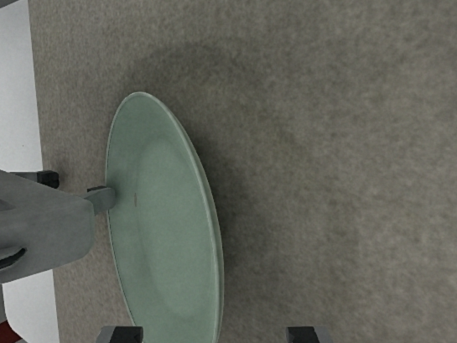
<question>how much to nudge the hand left or right for the spot at pixel <417, 136></question>
<answer>92 mm right</answer>
<question>Lateral shift needed to align the end effector with the spot at pixel <334, 200>?</question>
<answer>63 mm right</answer>
<question>gripper has to go left to reach the green plate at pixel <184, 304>?</question>
<answer>Yes</answer>
<question>Looking down the gripper's axis, how far ahead of the tips is the green plate?</question>
<answer>87 mm</answer>
<question>How far in front of the tool tip does the spot at pixel <334, 200> sit along the tool axis, ignoring sideways offset?</question>
<answer>57 mm</answer>
<question>Going by the picture from the wrist, should the gripper shift up or shift down to point at the spot at pixel <334, 200>?</question>
<answer>Up</answer>
<question>How far left/right must the TCP travel to sit in line with the spot at pixel <445, 85>?</question>
<answer>99 mm right</answer>
